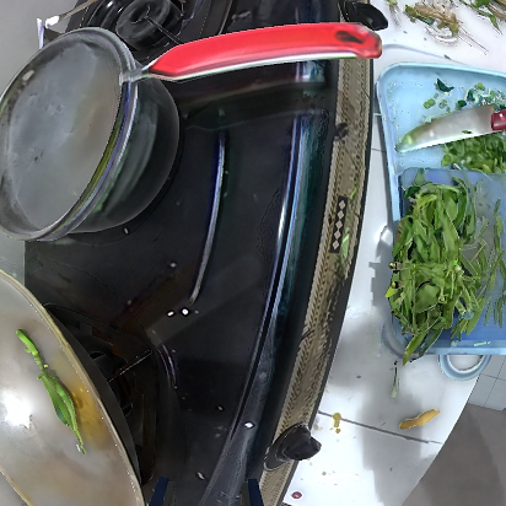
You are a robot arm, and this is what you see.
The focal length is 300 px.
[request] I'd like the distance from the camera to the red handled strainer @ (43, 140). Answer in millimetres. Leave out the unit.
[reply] 203
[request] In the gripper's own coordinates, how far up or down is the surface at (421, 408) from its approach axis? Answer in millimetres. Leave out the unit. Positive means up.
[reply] -61
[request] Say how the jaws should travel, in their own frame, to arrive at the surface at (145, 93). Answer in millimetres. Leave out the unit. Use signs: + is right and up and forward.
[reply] [-42, +201, +72]
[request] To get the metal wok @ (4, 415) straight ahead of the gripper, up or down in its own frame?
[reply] down
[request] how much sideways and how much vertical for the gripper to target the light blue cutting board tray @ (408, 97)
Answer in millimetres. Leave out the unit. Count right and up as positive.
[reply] [+203, +278]
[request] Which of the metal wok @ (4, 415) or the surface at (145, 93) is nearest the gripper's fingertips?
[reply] surface at (145, 93)
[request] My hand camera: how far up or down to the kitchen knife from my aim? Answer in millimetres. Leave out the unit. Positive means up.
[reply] +251
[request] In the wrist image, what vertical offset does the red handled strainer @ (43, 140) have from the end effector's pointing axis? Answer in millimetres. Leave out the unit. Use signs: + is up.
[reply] +204
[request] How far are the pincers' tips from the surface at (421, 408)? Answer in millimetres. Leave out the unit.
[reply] 297
